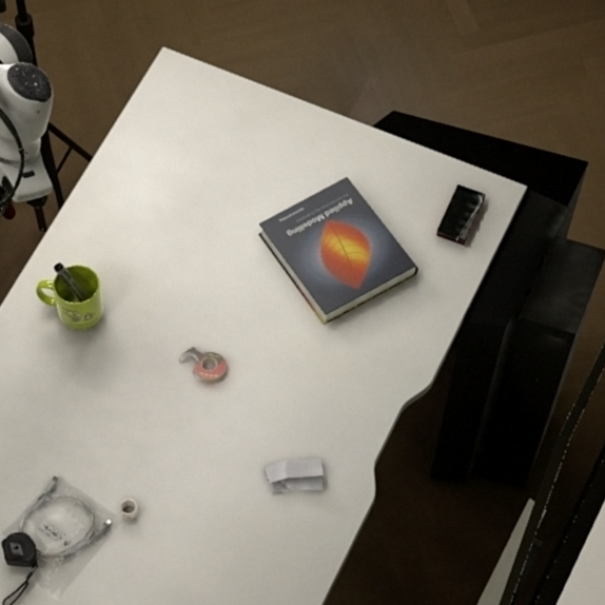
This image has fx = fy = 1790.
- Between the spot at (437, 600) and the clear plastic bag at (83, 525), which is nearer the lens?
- the clear plastic bag at (83, 525)
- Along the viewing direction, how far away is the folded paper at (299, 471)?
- 317 centimetres
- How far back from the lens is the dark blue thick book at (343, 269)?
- 336 centimetres
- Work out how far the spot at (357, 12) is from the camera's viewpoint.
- 465 centimetres
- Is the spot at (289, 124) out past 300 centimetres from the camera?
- yes
